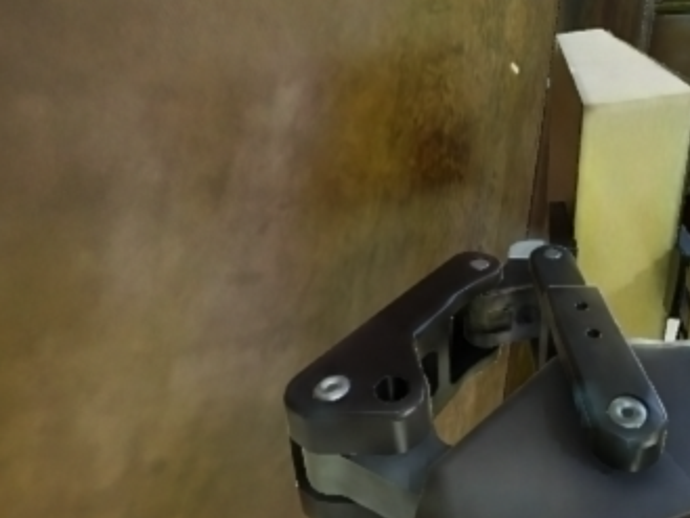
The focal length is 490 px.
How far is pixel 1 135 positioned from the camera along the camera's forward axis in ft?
0.63

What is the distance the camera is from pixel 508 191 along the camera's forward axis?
0.33 meters

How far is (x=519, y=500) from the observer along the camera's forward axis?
66 mm

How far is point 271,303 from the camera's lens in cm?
25.6

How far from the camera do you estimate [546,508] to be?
0.209 ft

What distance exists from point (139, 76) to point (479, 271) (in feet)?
0.49

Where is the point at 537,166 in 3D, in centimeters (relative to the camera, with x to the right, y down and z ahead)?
(15.4, -7.1, 34.5)

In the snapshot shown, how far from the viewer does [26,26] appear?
186mm

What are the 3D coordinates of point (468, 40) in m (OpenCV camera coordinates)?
(0.080, -0.133, 0.277)

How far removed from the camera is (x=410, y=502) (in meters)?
0.08

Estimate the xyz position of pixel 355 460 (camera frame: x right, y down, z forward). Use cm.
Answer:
(0.6, 3.1, 8.6)

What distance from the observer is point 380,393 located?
0.09 m

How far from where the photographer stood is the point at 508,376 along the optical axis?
0.39m
